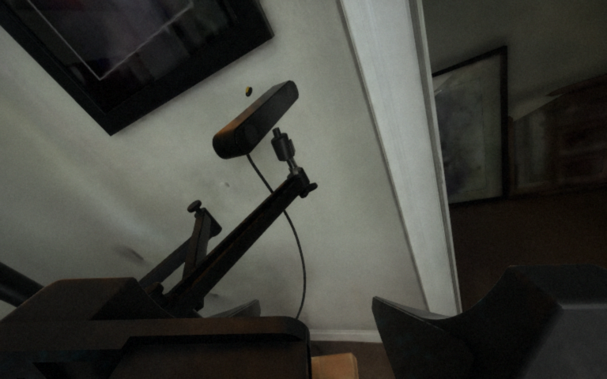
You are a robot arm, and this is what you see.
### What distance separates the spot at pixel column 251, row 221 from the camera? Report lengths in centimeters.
roughly 29.2 centimetres

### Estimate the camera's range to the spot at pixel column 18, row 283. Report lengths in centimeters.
roughly 29.9 centimetres

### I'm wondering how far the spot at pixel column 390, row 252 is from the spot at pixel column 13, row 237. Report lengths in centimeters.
roughly 176.8 centimetres

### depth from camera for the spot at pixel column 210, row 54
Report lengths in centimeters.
roughly 41.0 centimetres

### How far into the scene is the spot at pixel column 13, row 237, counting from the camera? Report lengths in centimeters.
roughly 112.5 centimetres

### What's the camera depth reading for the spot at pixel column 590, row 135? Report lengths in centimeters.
roughly 108.3 centimetres

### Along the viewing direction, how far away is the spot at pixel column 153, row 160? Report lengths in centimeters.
roughly 62.9 centimetres

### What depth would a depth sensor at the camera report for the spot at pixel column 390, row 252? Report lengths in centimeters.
roughly 68.4 centimetres

